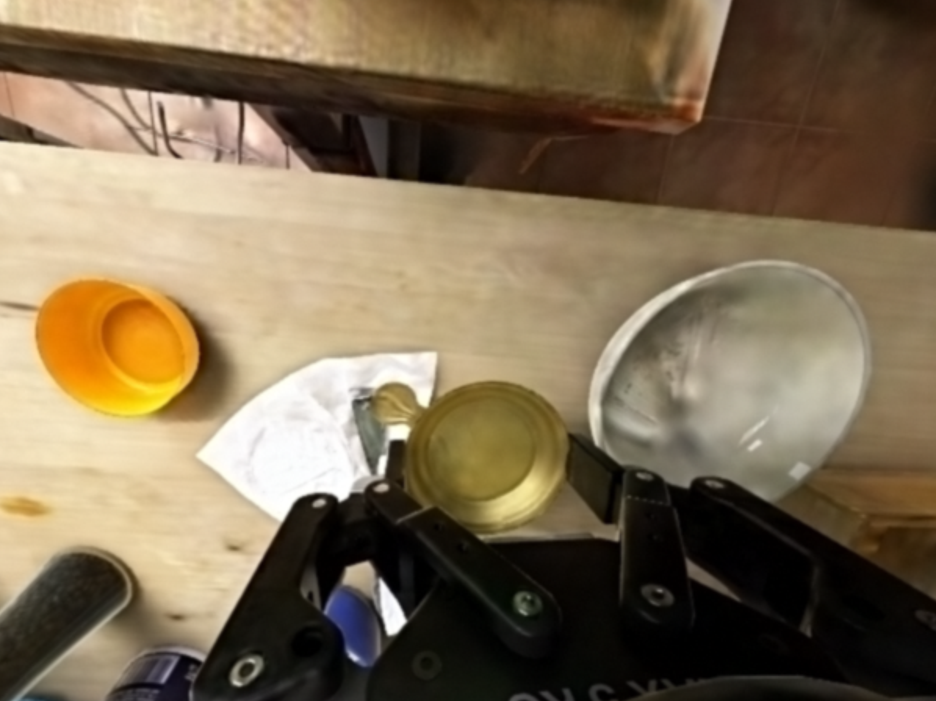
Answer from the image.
Q: In the tool frame, what's the up-or-down component of the offset to the orange container at (143, 334) from the tool axis? A rough figure will do.
A: Up: 5 cm.
Q: Estimate how much forward motion is left before the fingertips draw even with the orange container at (143, 334). A rough figure will do.
A: 7 cm.
Q: In which direction and by how much should the end effector translate sideways to align with the orange container at (143, 334)? A rough figure will do.
A: Left: 19 cm.
